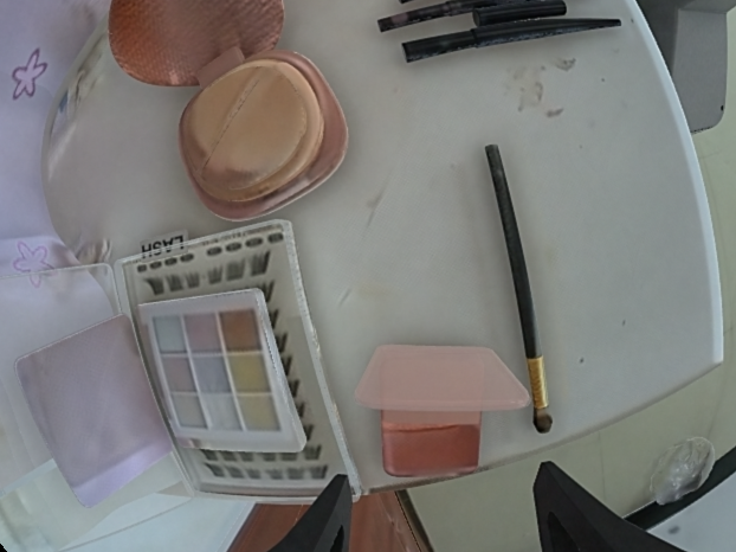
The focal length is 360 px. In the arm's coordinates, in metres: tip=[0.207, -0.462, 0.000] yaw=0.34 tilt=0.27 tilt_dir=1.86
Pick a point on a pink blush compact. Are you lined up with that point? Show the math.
Pink blush compact: at (440, 384)
Going straight down, the gripper lands at: (434, 408)
Gap right in the picture ≈ -0.001 m
Gap up in the picture ≈ 0.030 m
Picture right, in the arm's axes = (cos(yaw), sin(yaw)) = (cos(0.34), sin(0.34)) = (0.943, 0.333)
Picture up, in the arm's axes = (-sin(yaw), cos(yaw)) = (-0.333, 0.943)
Move = gap right × picture right + gap up × picture up = -0.001 × (0.943, 0.333) + 0.030 × (-0.333, 0.943) = (-0.011, 0.028) m
Goal = tip + move = (0.207, -0.462) + (-0.011, 0.028) = (0.196, -0.434) m
Distance to move = √((-0.011)² + 0.028²) = 0.030 m
Lined up (within 0.02 m)? 0.030 ≥ 0.02, so no
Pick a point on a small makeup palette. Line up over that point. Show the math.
Small makeup palette: at (192, 365)
Going straight down, the gripper lands at: (434, 408)
Gap right in the picture ≈ -0.108 m
Gap up in the picture ≈ 0.013 m
Picture right, in the arm's axes = (cos(yaw), sin(yaw)) = (cos(0.34), sin(0.34)) = (0.943, 0.333)
Picture up, in the arm's axes = (-sin(yaw), cos(yaw)) = (-0.333, 0.943)
Move = gap right × picture right + gap up × picture up = -0.108 × (0.943, 0.333) + 0.013 × (-0.333, 0.943) = (-0.106, -0.024) m
Goal = tip + move = (0.207, -0.462) + (-0.106, -0.024) = (0.101, -0.486) m
Distance to move = √((-0.106)² + (-0.024)²) = 0.109 m
Lined up before moving (within 0.02 m)? 0.109 ≥ 0.02, so no
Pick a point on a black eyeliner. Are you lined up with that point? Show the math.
Black eyeliner: at (465, 8)
Going straight down, the gripper lands at: (434, 408)
Gap right in the picture ≈ 0.016 m
Gap up in the picture ≈ 0.176 m
Picture right, in the arm's axes = (cos(yaw), sin(yaw)) = (cos(0.34), sin(0.34)) = (0.943, 0.333)
Picture up, in the arm's axes = (-sin(yaw), cos(yaw)) = (-0.333, 0.943)
Move = gap right × picture right + gap up × picture up = 0.016 × (0.943, 0.333) + 0.176 × (-0.333, 0.943) = (-0.044, 0.171) m
Goal = tip + move = (0.207, -0.462) + (-0.044, 0.171) = (0.163, -0.291) m
Distance to move = √((-0.044)² + 0.171²) = 0.177 m
Lined up (within 0.02 m)? 0.177 ≥ 0.02, so no
